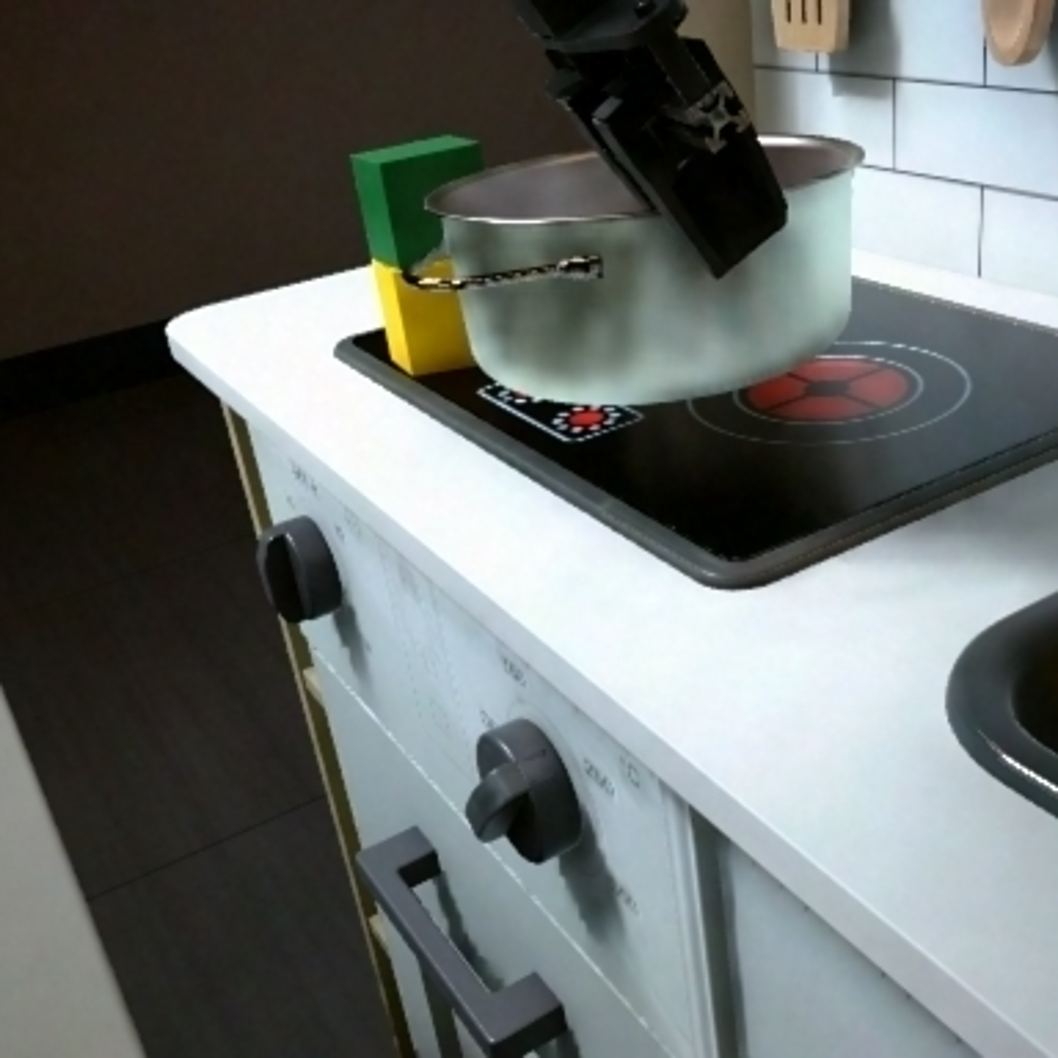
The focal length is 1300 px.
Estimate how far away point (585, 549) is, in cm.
34.3
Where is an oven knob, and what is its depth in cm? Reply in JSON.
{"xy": [541, 783], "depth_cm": 34.0}
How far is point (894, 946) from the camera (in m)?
0.214
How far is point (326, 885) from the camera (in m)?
1.066
